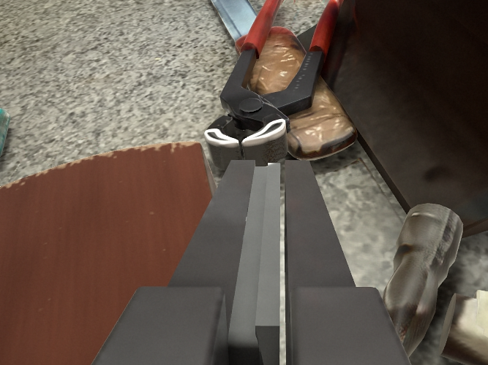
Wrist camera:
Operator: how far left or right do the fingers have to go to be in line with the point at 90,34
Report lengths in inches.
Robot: 6.1 inches left
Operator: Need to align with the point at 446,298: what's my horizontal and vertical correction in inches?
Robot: 2.8 inches right, 3.1 inches down
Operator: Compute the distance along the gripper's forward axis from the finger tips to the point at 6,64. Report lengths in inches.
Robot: 11.3 inches
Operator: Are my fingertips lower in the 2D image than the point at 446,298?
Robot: no
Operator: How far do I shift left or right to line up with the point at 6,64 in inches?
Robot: 8.3 inches left
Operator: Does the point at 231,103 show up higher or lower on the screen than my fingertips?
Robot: higher
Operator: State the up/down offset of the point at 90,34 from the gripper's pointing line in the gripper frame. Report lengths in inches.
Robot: 0.3 inches up
